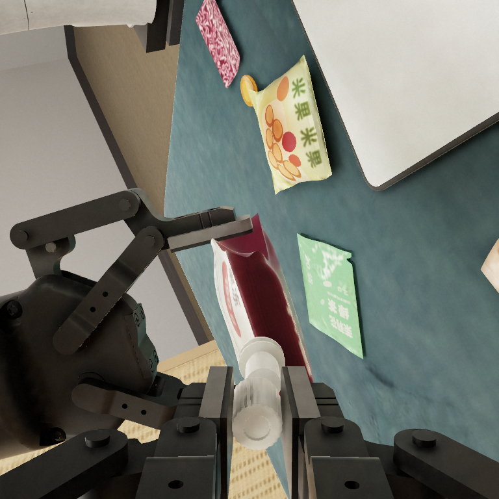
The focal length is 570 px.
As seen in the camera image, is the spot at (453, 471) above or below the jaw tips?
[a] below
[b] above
a
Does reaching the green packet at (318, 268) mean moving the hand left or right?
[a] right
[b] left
a
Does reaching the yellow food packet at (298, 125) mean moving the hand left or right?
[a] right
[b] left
a
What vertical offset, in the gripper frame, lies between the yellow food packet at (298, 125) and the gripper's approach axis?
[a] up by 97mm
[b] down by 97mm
a
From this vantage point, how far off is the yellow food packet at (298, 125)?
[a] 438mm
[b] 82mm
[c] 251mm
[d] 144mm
a
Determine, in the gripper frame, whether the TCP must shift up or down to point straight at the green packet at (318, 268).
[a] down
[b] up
a
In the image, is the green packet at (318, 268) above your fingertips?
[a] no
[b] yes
b
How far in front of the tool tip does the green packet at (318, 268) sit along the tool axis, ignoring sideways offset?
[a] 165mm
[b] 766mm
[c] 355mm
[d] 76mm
c
